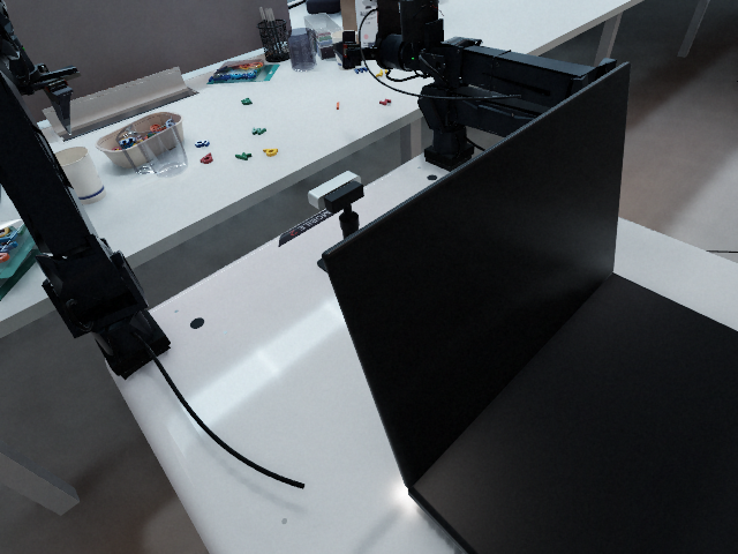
From the lens, the black mesh pen holder at 286,55 is about 131.1 cm away.
distance from the black mesh pen holder at 286,55 to the clear container at 157,140 is roughly 68.5 cm
The segment joining the spot at 371,51 and the spot at 631,458 has a length of 71.9 cm.
In terms of distance to the camera, between the spot at 59,362 and the clear container at 157,140 the larger belongs to the spot at 59,362.
